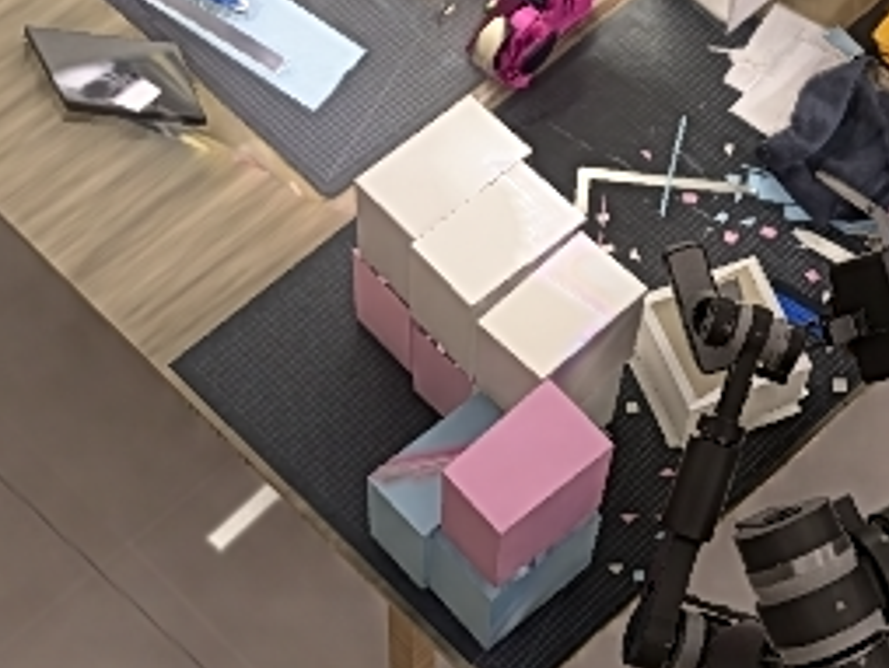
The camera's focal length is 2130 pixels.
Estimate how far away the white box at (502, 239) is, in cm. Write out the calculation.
Actual size ≈ 21.7 cm
Opposite edges: (426, 328), (549, 185)
Apparent size = √((549 - 426)² + (328 - 185)²) = 189 px
Distance = focal length · actual size / apparent size = 2130 · 21.7 / 189 = 244.6 cm
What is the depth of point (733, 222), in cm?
272.1
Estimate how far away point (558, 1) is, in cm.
271.7
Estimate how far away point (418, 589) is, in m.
2.488
